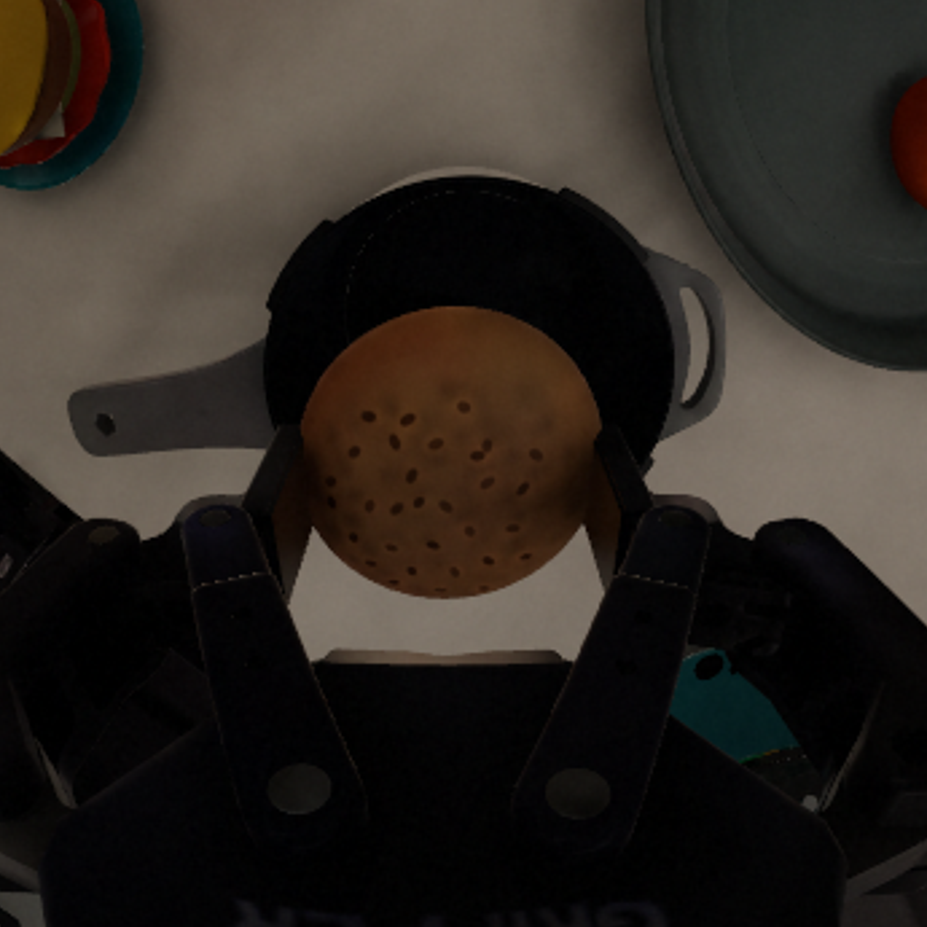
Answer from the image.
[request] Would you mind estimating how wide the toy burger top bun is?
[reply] 5.8 centimetres
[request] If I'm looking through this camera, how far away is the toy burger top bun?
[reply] 12.9 centimetres
